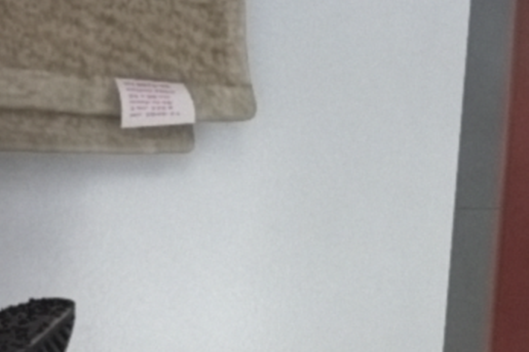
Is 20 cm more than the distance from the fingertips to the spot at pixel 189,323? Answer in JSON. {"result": true}
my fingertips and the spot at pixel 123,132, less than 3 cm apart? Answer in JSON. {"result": false}
